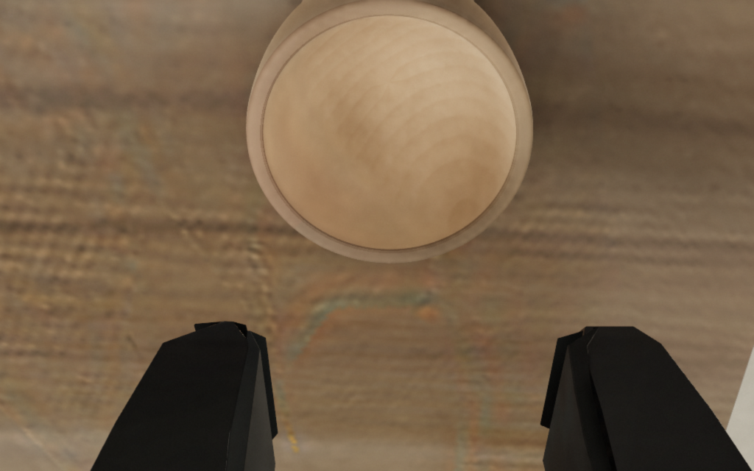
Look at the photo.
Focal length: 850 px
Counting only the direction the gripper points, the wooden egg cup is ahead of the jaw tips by 7.4 centimetres.
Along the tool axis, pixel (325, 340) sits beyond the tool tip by 8.5 centimetres.
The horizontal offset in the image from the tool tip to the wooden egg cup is 0.3 centimetres to the left.
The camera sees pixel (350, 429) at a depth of 24.5 centimetres.
